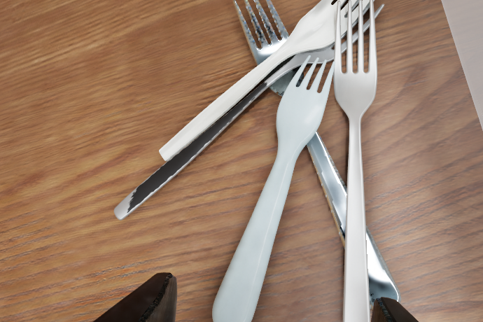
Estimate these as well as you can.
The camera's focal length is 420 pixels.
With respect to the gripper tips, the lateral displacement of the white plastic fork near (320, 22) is 2.1 centimeters to the right.
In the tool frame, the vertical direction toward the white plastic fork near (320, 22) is up.
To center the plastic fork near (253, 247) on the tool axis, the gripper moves 1.3 centimeters to the left and 6.9 centimeters down.
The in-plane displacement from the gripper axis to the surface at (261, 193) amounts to 1.0 centimeters to the left and 4.7 centimeters down.
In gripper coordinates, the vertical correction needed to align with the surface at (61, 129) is 3.3 centimeters down.
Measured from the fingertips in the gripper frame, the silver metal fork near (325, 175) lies 2.4 centimeters to the right, 3.5 centimeters down and 13.4 centimeters forward.
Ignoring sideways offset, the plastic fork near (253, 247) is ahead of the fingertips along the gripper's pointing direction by 11.3 centimeters.
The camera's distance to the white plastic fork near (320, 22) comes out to 25.7 centimeters.
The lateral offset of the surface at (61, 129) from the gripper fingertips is 14.8 centimeters to the left.
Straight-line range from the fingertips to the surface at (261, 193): 14.0 centimeters.
